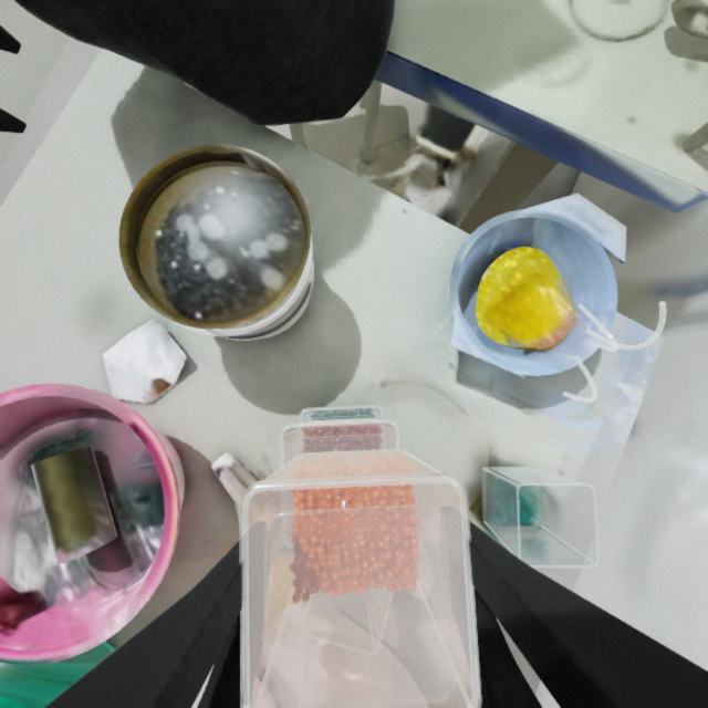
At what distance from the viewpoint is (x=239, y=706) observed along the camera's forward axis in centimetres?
7.8

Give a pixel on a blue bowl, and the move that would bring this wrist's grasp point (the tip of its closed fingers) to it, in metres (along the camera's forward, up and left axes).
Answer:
(562,231), offset (0.157, 0.141, -0.151)

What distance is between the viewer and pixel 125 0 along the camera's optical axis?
0.18 m

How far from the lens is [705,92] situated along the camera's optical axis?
31.7cm

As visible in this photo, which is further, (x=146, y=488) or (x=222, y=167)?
(x=146, y=488)

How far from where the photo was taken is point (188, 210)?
0.21 metres

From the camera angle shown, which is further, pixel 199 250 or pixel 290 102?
pixel 290 102

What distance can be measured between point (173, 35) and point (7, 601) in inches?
13.82

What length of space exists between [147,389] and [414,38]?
0.37 m

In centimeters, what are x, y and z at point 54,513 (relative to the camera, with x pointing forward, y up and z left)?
(20.6, -9.0, 16.9)

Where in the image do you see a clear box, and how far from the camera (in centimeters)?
[530, 513], 26.7 centimeters

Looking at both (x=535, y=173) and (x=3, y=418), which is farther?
(x=535, y=173)

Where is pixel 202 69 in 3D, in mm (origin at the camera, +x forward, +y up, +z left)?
(226, 176, 93)

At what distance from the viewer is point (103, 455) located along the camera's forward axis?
0.24m

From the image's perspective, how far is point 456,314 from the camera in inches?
9.96

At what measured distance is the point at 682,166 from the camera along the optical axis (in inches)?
12.16

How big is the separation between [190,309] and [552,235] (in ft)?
0.84

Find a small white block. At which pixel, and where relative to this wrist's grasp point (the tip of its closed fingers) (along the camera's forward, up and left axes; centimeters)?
(147, 374), offset (17.4, 3.7, 15.9)

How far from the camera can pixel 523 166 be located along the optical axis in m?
0.49

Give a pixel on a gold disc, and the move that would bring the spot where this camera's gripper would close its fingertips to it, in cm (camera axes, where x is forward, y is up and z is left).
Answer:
(220, 240), offset (10.4, 11.8, 7.7)

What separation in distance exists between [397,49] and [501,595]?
0.39m
